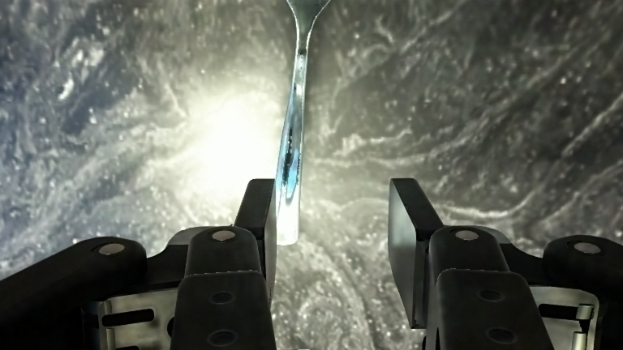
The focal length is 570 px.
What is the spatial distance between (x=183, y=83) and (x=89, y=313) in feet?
0.558

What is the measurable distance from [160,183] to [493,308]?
0.231 metres

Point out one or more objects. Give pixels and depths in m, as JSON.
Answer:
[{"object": "silver fork", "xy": [290, 228], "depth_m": 0.290}]

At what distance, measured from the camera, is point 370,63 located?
244 millimetres

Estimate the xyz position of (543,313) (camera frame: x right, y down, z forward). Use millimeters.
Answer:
(39, 23, 96)

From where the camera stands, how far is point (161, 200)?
0.933ft

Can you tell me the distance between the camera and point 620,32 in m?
0.238

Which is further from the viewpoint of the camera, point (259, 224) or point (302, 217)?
point (302, 217)

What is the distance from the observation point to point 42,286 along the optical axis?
8.3 cm

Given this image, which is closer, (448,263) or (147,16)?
(448,263)

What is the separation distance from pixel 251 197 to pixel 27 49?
165mm

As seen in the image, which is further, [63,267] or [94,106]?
[94,106]

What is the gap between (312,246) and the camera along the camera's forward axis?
30.2cm

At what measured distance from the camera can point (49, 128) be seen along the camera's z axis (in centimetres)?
26.1

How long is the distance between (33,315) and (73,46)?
0.187 metres

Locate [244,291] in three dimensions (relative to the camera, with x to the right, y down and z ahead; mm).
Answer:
(-9, 15, 74)

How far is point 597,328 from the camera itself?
94mm

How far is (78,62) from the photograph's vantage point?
24.3 centimetres
